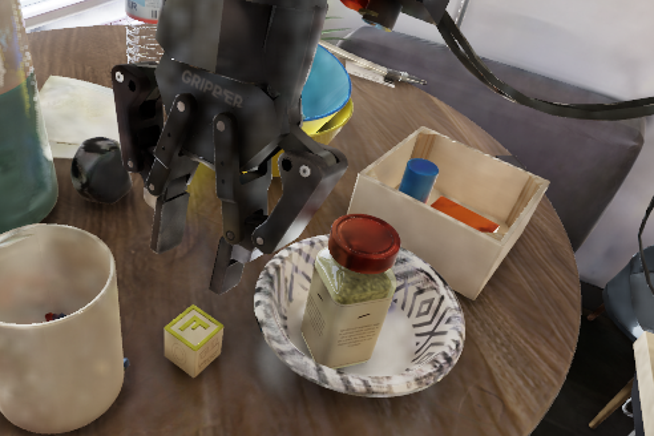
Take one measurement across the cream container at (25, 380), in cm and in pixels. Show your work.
True size ≈ 12.2 cm
Endpoints: (9, 231), (96, 418)
Size in pixels = √((96 - 9)² + (418 - 231)²) = 206 px
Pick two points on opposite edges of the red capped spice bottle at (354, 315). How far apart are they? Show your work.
True size ≈ 5.3 cm
Endpoints: (307, 300), (382, 325)
Size in pixels = √((382 - 307)² + (325 - 300)²) = 79 px
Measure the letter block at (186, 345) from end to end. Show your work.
True size ≈ 4.2 cm
Endpoints: (171, 361), (214, 319)
Size in pixels = √((214 - 171)² + (361 - 319)²) = 60 px
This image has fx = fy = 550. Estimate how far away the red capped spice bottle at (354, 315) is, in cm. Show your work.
Distance = focal length × true size / size in pixels = 550 × 5.3 / 79 = 36.9 cm
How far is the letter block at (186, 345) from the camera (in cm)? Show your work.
Distance = focal length × true size / size in pixels = 550 × 4.2 / 60 = 38.5 cm
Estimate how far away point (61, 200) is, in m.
0.50
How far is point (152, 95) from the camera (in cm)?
30.2
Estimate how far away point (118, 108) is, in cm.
30.4
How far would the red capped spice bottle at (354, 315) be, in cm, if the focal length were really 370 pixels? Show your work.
Distance = focal length × true size / size in pixels = 370 × 5.3 / 79 = 24.8 cm
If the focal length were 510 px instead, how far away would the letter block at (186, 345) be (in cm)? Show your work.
Distance = focal length × true size / size in pixels = 510 × 4.2 / 60 = 35.7 cm
